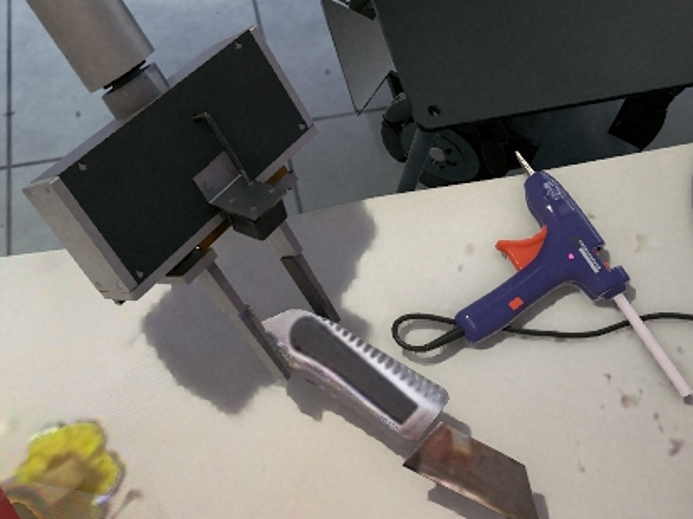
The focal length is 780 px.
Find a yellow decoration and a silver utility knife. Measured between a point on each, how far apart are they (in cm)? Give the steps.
Yellow decoration: at (78, 457), depth ≈ 49.2 cm
Silver utility knife: at (358, 375), depth ≈ 47.5 cm
Gap across the image ≈ 18.4 cm
Depth gap = 49.2 - 47.5 = 1.7 cm
Straight-line distance = √(gap across the image² + depth gap²) = √(18.4² + 1.7²) = 18.5 cm
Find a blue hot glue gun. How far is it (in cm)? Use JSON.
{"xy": [574, 262], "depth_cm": 54.1}
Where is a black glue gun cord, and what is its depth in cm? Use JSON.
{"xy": [437, 343], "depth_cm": 52.1}
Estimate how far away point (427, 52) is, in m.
0.79
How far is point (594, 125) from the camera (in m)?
0.96
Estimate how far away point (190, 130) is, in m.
0.43
